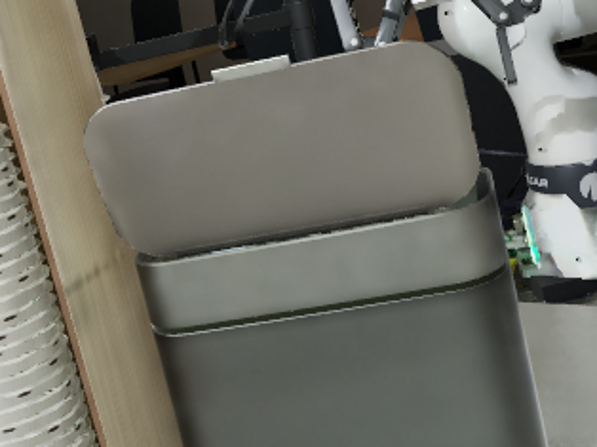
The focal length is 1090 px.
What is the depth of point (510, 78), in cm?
71.5
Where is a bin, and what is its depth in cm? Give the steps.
Location: (297, 269)
Edge pixels: (155, 348), (511, 271)
Size in pixels = sqrt((511 - 155)**2 + (348 - 271)**2) = 364 px
True size ~ 23.5 cm
Distance = focal length * true size / size in pixels = 1090 * 23.5 / 364 = 70.4 cm
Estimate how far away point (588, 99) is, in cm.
128.3
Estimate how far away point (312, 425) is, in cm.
70.3
